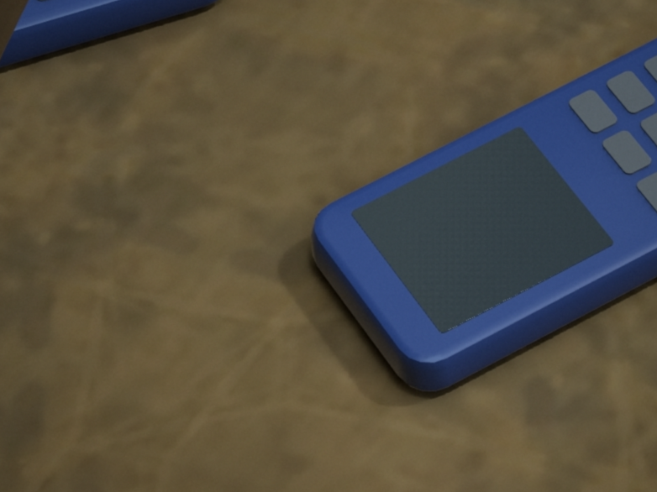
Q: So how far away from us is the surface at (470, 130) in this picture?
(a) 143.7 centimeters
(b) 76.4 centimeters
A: (b) 76.4 centimeters
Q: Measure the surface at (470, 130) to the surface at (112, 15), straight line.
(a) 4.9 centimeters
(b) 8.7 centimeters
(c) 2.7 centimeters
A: (b) 8.7 centimeters
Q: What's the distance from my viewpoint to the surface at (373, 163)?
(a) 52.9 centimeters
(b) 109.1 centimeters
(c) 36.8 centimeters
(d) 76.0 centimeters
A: (d) 76.0 centimeters
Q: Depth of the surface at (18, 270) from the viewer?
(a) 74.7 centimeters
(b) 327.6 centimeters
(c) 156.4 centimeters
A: (a) 74.7 centimeters
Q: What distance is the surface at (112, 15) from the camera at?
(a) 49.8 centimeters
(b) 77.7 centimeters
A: (b) 77.7 centimeters
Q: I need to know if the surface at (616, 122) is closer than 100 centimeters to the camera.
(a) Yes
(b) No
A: (a) Yes
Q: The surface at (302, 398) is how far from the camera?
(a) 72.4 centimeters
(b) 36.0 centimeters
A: (a) 72.4 centimeters
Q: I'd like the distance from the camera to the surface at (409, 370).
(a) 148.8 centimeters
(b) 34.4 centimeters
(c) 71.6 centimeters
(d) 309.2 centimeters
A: (c) 71.6 centimeters
